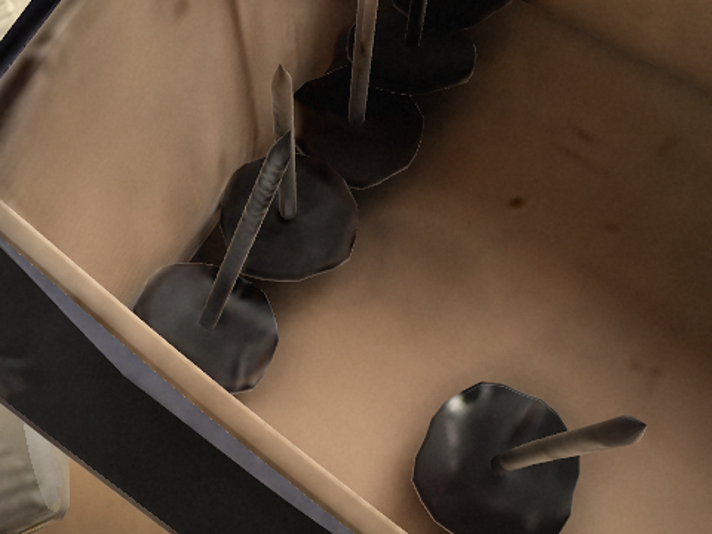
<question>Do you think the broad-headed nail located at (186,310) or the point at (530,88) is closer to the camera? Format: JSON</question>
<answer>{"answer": "broad-headed nail located at (186,310)"}</answer>
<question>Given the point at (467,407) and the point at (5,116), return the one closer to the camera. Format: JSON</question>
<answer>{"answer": "point at (5,116)"}</answer>
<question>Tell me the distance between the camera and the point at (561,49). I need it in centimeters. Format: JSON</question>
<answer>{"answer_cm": 17.8}</answer>
